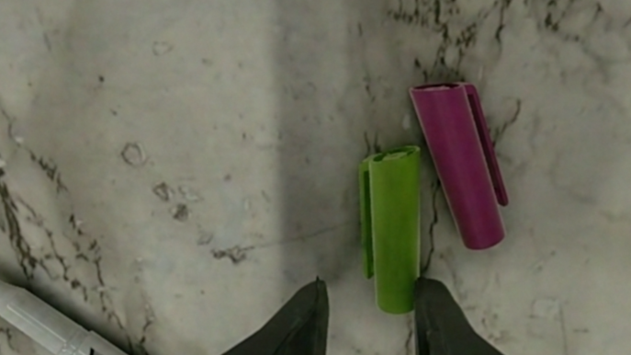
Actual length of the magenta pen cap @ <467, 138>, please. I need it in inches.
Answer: 1.6 inches.
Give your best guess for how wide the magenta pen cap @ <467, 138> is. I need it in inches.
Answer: 0.6 inches.
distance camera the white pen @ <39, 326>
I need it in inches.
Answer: 6.0 inches.
